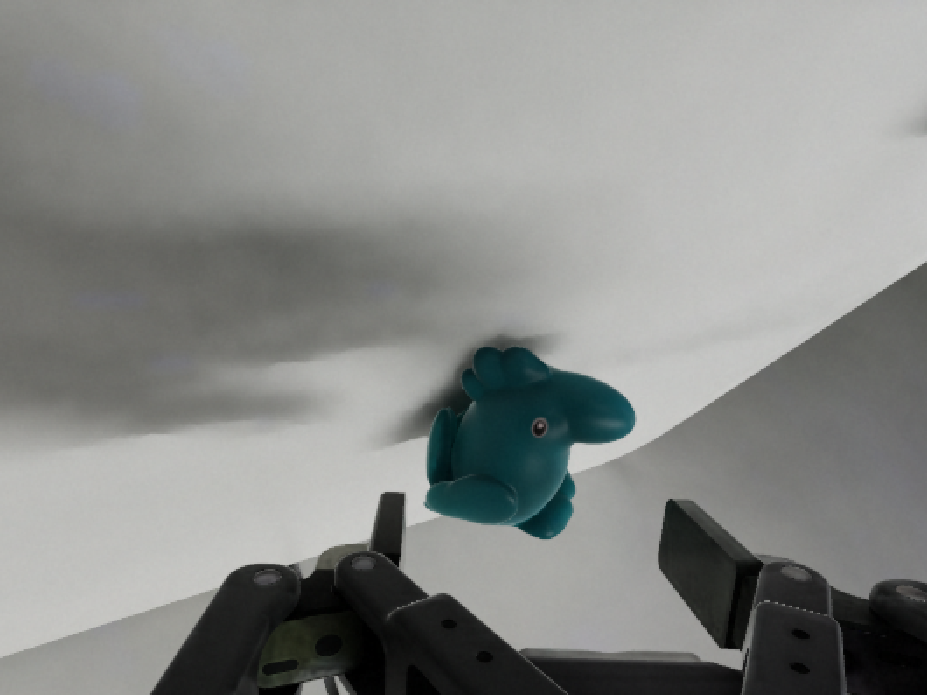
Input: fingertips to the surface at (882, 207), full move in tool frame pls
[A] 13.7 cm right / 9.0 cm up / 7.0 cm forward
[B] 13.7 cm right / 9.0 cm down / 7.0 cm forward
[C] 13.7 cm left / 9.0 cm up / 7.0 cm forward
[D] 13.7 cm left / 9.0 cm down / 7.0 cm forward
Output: A
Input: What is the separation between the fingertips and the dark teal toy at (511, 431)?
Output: 2.8 cm.
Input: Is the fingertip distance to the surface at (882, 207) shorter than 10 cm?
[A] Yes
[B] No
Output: B
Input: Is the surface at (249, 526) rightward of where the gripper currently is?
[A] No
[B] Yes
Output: A
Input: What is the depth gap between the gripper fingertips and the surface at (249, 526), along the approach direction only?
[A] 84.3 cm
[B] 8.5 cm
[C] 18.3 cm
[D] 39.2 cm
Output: B
